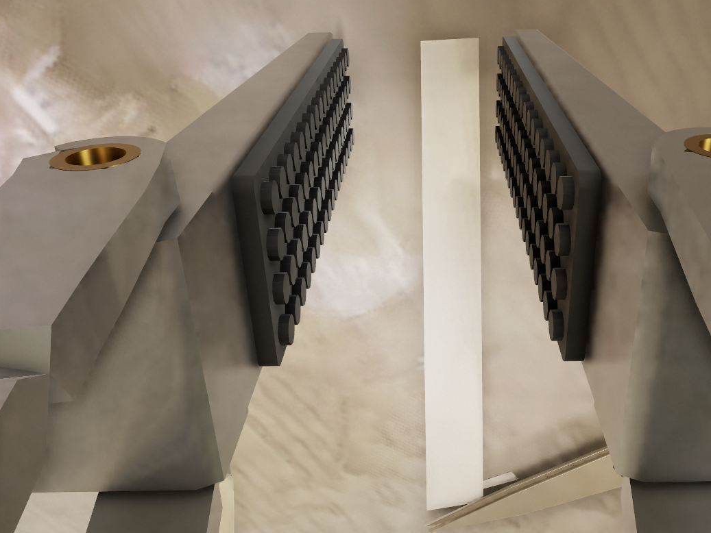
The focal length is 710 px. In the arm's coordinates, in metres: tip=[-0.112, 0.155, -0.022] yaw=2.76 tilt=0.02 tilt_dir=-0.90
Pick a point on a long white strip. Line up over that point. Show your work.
Long white strip: pixel (452, 130)
Spot straight below the gripper: (428, 51)
Gap right in the picture ≈ 0.006 m
Gap up in the picture ≈ -0.019 m
Picture right, in the arm's axes = (cos(yaw), sin(yaw)) = (cos(2.76), sin(2.76)) = (-0.928, 0.372)
Picture up, in the arm's axes = (-sin(yaw), cos(yaw)) = (-0.372, -0.928)
Move = gap right * picture right + gap up * picture up = 0.006 * (-0.928, 0.372) + (-0.019) * (-0.372, -0.928) = (0.001, 0.020) m
New position = tip + move = (-0.112, 0.155) + (0.001, 0.020) = (-0.111, 0.175) m
Length of the move = sqrt(0.001^2 + 0.020^2) = 0.02002 m
Lined up already (within 0.02 m)? 0.02002 >= 0.02, so no
